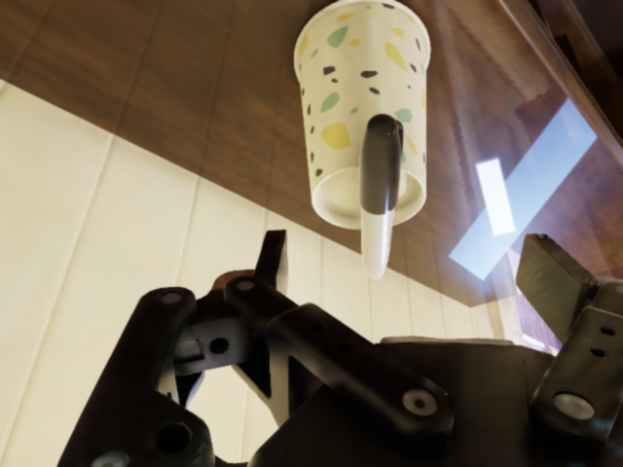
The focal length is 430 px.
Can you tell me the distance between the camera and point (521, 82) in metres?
0.292

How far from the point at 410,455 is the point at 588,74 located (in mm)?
674

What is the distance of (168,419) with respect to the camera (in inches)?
2.92

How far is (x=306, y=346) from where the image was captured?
87 mm

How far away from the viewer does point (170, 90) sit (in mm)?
306

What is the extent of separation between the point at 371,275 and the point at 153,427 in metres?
0.208

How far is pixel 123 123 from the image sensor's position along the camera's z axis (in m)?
0.335

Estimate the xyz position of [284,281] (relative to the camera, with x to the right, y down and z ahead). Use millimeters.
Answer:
(-9, 16, 138)

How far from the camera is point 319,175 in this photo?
0.212m

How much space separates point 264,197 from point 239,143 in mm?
76

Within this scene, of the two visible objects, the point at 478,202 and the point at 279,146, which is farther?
the point at 478,202

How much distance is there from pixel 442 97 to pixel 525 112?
6.5 centimetres

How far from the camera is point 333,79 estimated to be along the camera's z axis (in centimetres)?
22.7

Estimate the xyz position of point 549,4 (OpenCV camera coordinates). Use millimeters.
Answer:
(277, -267, 500)

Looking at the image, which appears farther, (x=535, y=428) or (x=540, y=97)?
(x=540, y=97)

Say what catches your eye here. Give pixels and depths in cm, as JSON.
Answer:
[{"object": "marker pen", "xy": [379, 247], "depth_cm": 23.2}]

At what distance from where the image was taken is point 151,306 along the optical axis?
106 mm

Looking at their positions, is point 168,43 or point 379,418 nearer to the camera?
point 379,418
